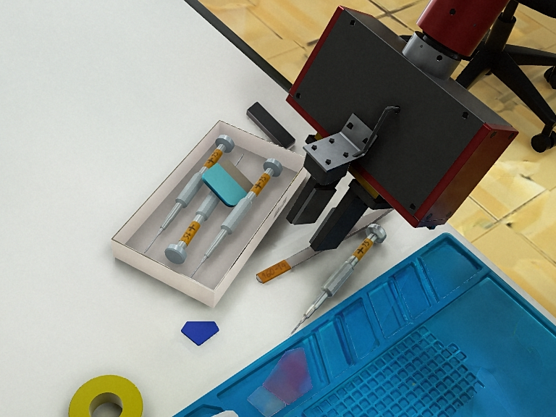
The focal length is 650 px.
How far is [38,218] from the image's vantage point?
0.541 metres

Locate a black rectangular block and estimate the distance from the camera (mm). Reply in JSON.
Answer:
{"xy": [272, 129], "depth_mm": 634}

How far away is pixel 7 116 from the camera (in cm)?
61.6

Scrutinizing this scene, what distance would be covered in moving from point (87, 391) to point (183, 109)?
1.024 feet

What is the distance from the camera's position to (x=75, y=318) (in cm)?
48.5

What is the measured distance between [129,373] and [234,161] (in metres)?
0.228

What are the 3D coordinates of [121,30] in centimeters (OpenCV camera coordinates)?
(-17.5, -19.9, 72.4)

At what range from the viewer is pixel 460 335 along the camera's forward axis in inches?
20.06

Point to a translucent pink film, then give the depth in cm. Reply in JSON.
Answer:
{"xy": [291, 367], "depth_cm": 47.3}

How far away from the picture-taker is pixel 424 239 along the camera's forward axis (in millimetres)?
573

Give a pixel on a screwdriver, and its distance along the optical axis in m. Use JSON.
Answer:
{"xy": [197, 183], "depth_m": 0.568}

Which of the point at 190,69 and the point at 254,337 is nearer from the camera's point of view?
the point at 254,337

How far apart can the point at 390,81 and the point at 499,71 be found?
1470mm

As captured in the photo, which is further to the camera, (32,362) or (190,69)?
(190,69)

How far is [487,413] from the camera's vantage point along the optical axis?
46.9 cm

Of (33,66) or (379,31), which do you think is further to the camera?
(33,66)

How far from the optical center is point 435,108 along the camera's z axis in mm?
421

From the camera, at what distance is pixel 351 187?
472 mm

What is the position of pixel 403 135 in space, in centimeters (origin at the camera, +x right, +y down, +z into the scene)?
(8.4, -4.9, 43.8)

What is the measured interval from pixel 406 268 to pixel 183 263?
0.607 feet
